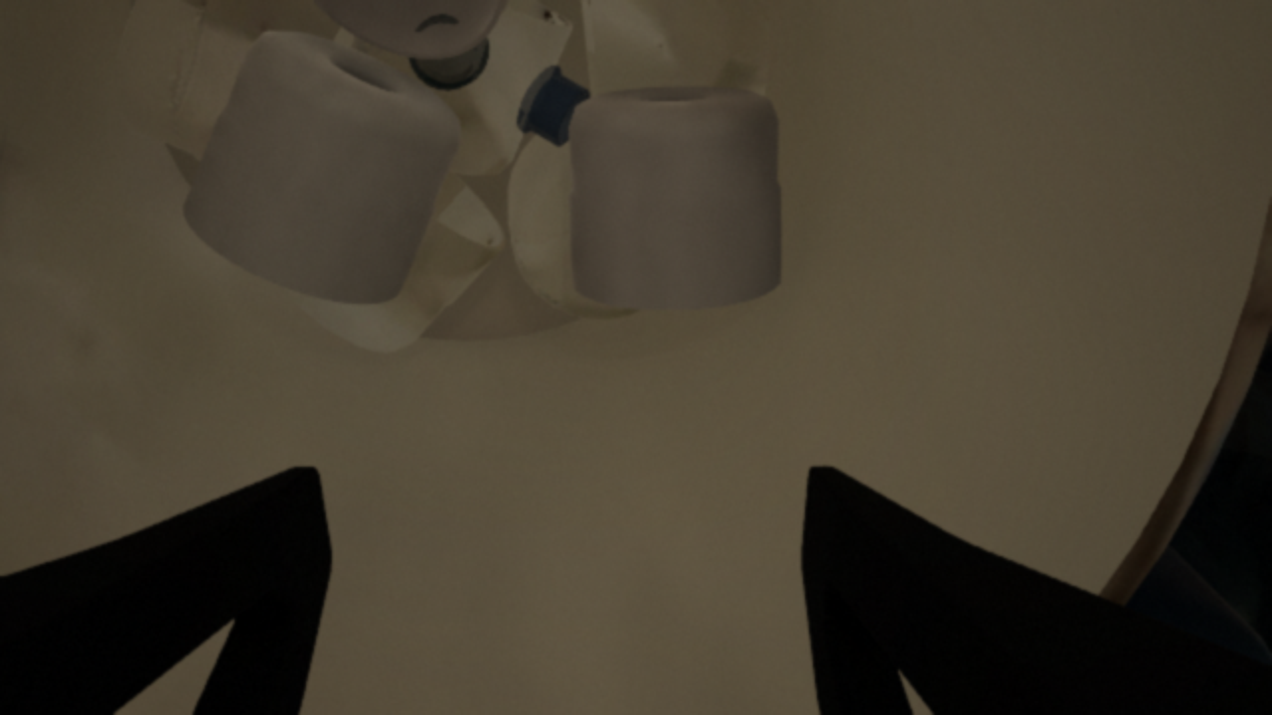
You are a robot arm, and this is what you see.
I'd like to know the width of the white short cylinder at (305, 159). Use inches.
About 2.3 inches

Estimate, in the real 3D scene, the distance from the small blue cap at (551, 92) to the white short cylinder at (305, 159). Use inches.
About 3.4 inches

